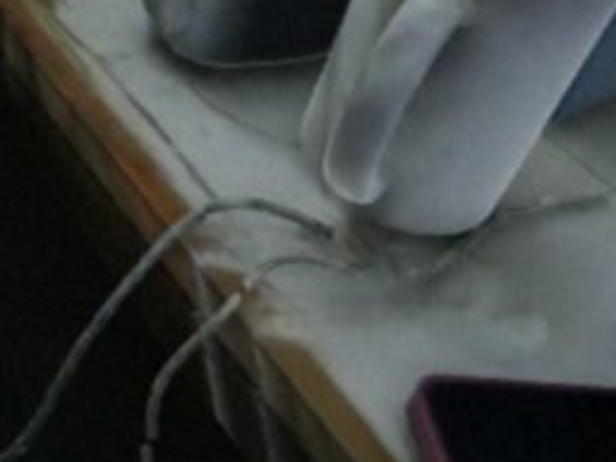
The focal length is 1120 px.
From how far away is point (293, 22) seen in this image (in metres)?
0.417

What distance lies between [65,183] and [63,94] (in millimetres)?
31

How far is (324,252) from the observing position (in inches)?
14.35

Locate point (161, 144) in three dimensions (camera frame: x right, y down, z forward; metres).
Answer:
(-0.049, -0.029, 0.377)

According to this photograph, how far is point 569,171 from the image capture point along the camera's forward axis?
0.455 m

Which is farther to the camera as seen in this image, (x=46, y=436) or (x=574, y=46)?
(x=46, y=436)

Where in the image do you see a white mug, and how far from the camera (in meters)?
[387, 118], 0.311 meters

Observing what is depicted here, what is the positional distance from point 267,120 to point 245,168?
0.106 ft

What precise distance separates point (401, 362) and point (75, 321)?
0.329m

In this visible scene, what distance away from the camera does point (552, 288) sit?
39.2cm

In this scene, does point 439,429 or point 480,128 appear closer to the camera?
point 439,429

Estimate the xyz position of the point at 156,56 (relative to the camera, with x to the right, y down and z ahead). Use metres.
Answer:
(-0.056, -0.065, 0.414)

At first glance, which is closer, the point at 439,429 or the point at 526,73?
the point at 439,429

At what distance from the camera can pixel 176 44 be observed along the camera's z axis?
0.401m

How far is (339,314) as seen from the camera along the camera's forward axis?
1.133ft

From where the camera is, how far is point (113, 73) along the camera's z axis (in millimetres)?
397

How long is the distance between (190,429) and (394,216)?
24.6 cm

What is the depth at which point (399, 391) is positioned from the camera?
330 mm
